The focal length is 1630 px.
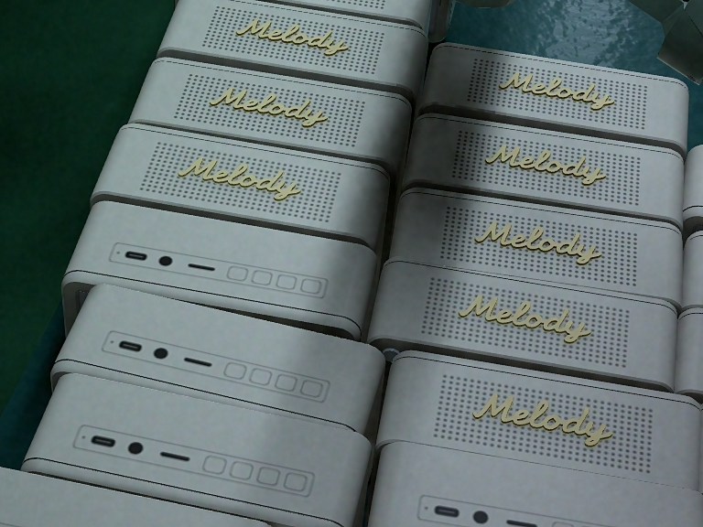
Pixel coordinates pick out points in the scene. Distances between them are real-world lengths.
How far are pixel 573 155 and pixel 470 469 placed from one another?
20.7 centimetres

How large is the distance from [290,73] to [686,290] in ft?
0.782

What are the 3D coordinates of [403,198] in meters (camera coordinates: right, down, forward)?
(0.025, -0.032, 0.800)

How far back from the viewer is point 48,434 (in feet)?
2.242

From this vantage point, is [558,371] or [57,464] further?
[558,371]

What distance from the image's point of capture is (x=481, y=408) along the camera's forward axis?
708 millimetres

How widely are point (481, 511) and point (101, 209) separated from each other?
0.783 ft

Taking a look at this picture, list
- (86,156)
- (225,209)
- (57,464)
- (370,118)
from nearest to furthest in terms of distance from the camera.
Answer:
1. (57,464)
2. (225,209)
3. (370,118)
4. (86,156)

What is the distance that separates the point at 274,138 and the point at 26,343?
0.187 metres

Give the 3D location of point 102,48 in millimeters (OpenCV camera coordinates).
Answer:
(-162, -140, 1060)

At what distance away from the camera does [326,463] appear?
68.2cm

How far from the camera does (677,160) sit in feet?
2.719

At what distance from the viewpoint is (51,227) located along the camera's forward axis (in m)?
0.947

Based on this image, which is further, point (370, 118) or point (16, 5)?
point (16, 5)

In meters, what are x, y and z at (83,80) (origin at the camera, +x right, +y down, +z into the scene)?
(-0.170, -0.117, 1.038)

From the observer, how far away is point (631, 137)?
839mm

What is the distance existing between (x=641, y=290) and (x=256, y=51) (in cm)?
24.5

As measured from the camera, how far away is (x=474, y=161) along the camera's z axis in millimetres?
816

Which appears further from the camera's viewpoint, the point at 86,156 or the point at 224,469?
the point at 86,156

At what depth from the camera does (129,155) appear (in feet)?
2.630

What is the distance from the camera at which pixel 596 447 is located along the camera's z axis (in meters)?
0.697

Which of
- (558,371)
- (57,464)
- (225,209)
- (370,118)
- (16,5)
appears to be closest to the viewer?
(57,464)

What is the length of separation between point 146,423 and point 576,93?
1.002 feet
